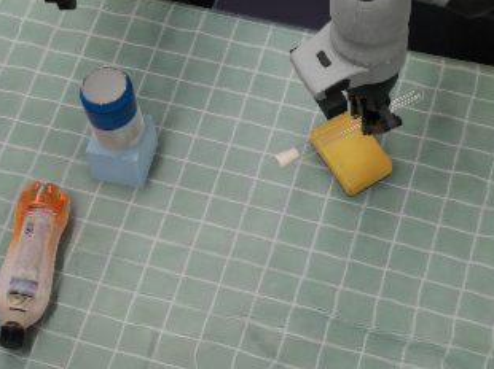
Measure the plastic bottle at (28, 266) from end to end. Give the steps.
Physical size ≈ 18.6 cm
Endpoints: (13, 327), (49, 182)
Size in the image = √((49 − 13)² + (327 − 182)²) = 149 px
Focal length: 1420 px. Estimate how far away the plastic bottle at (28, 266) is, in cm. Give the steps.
Distance from the camera = focal length × physical size ÷ size in the image = 1420 × 18.6 ÷ 149 = 177.3 cm
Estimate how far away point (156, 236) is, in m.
1.774
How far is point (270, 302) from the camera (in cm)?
171.4
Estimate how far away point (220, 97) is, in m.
1.881
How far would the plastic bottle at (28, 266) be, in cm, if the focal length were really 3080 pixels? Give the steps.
Distance from the camera = focal length × physical size ÷ size in the image = 3080 × 18.6 ÷ 149 = 384.5 cm
